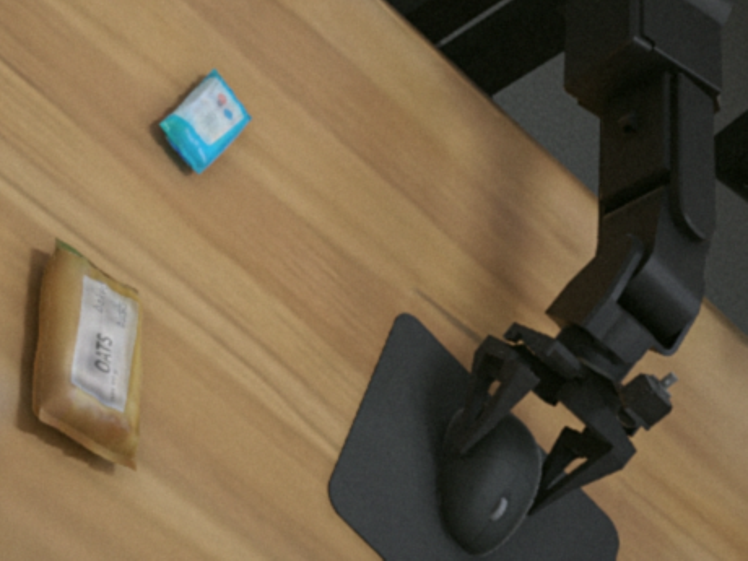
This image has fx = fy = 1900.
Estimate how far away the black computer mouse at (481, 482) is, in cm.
139.6
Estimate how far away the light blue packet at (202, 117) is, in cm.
133.9
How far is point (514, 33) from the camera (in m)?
2.11
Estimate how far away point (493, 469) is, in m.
1.33
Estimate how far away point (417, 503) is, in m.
1.32
